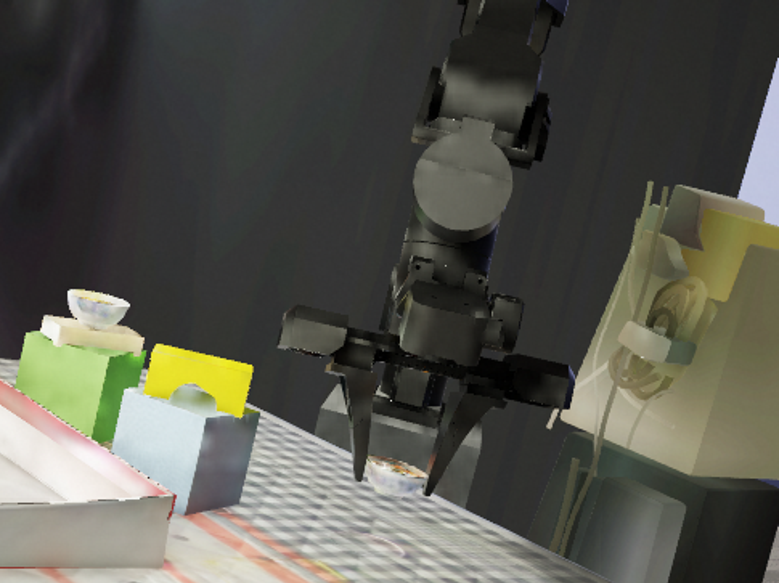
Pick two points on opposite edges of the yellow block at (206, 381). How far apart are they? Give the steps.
True size ≈ 5.9 cm
Edges: (147, 368), (247, 391)
Size in pixels = √((247 − 147)² + (391 − 368)²) = 103 px
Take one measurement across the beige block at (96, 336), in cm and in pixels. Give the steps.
True size ≈ 6.6 cm
Edges: (42, 329), (142, 343)
Size in pixels = √((142 − 42)² + (343 − 329)²) = 101 px
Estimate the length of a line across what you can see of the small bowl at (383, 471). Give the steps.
True size ≈ 3.7 cm
Edges: (364, 469), (420, 487)
Size in pixels = √((420 − 364)² + (487 − 469)²) = 59 px
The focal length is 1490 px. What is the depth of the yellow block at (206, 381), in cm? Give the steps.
Depth = focal length × true size / size in pixels = 1490 × 5.9 / 103 = 85.3 cm
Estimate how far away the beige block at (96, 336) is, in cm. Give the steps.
Depth = focal length × true size / size in pixels = 1490 × 6.6 / 101 = 97.4 cm
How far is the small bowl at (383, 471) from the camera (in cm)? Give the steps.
Depth = focal length × true size / size in pixels = 1490 × 3.7 / 59 = 93.4 cm
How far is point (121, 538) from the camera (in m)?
0.72
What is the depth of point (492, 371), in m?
0.95
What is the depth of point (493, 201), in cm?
85.4
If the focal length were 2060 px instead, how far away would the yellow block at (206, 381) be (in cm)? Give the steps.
Depth = focal length × true size / size in pixels = 2060 × 5.9 / 103 = 118.0 cm
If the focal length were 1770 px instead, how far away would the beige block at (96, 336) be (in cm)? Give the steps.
Depth = focal length × true size / size in pixels = 1770 × 6.6 / 101 = 115.7 cm
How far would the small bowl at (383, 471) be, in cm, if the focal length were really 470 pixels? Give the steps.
Depth = focal length × true size / size in pixels = 470 × 3.7 / 59 = 29.5 cm
